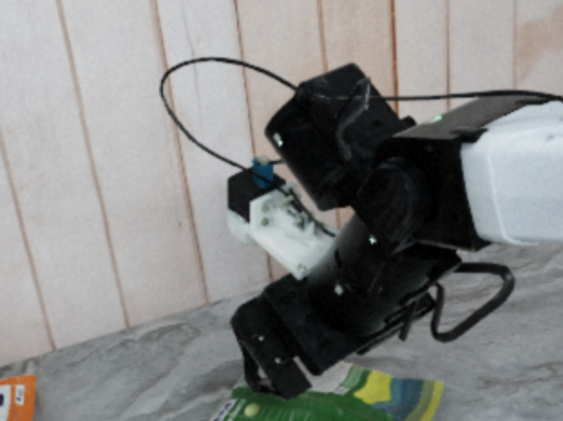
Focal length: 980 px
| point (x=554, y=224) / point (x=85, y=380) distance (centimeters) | 48.1 |
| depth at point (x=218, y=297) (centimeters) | 90.6 |
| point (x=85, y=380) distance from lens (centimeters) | 81.7 |
